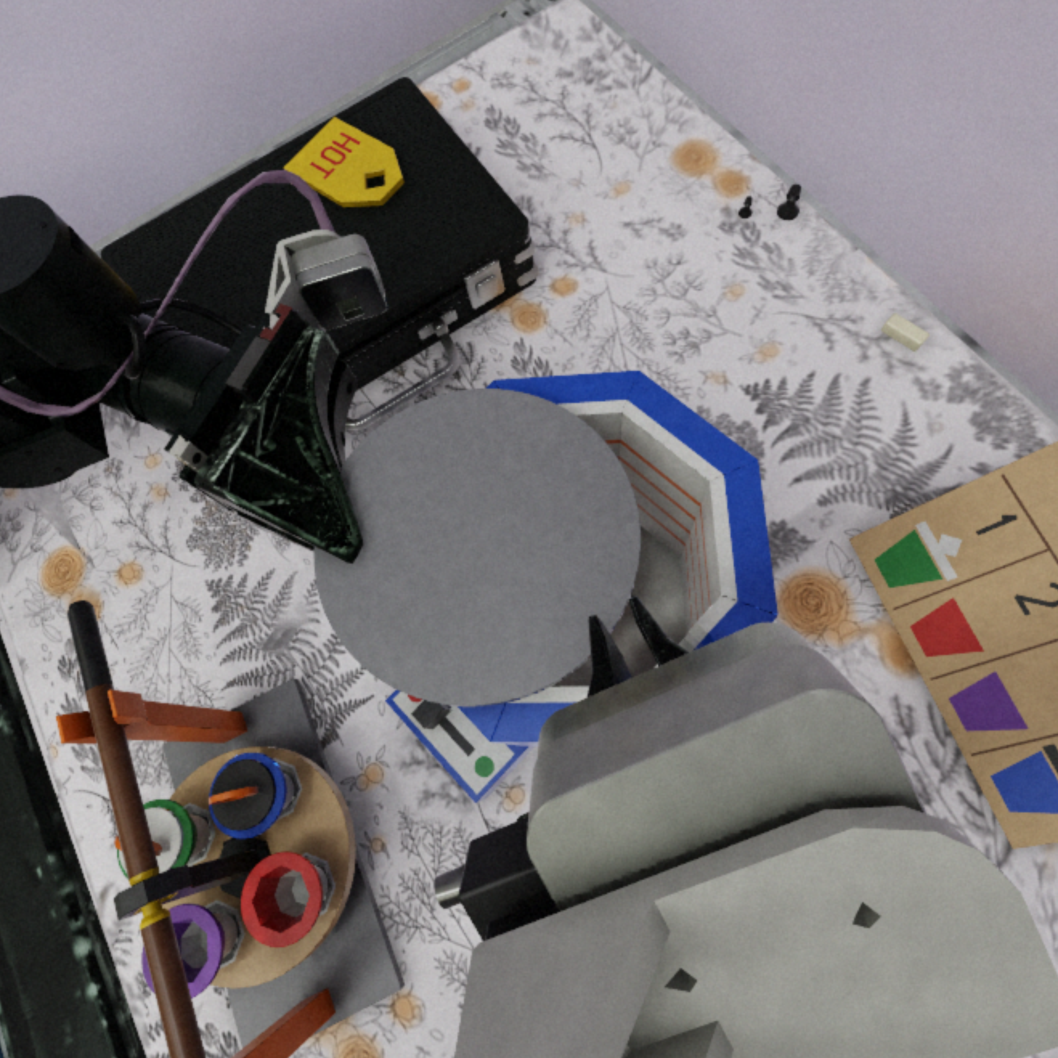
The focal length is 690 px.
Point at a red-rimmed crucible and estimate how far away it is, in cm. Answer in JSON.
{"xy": [281, 901], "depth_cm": 38.4}
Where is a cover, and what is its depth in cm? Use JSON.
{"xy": [496, 557], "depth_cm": 32.6}
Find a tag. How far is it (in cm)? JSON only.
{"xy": [347, 153], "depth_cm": 54.4}
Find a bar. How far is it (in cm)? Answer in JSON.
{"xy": [81, 623], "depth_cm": 36.1}
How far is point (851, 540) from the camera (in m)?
0.456
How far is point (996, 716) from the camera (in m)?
0.396
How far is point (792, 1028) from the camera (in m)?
0.073
